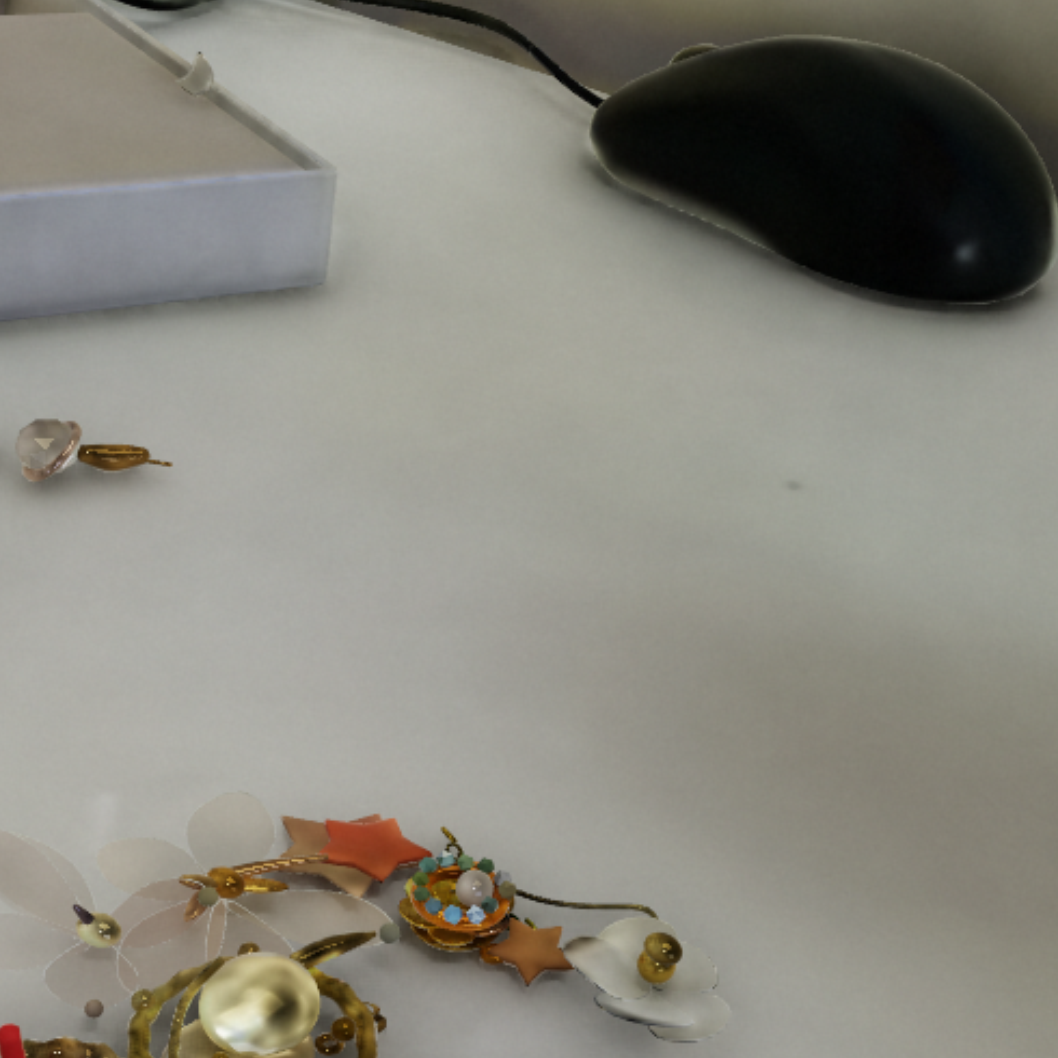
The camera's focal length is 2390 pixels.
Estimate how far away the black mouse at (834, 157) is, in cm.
53.3
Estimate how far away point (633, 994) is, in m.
0.283
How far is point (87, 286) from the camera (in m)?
0.433
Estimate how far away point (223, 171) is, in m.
0.449
